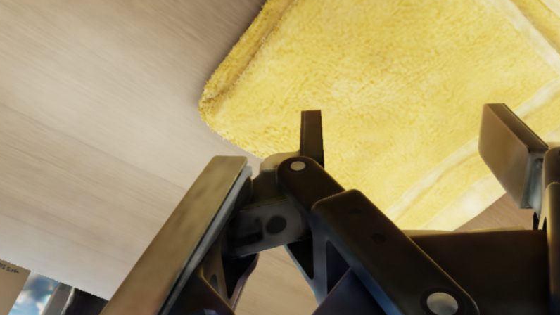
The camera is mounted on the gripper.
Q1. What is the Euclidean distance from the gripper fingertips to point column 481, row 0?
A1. approx. 6.5 cm

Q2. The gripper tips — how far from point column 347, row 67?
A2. approx. 5.3 cm

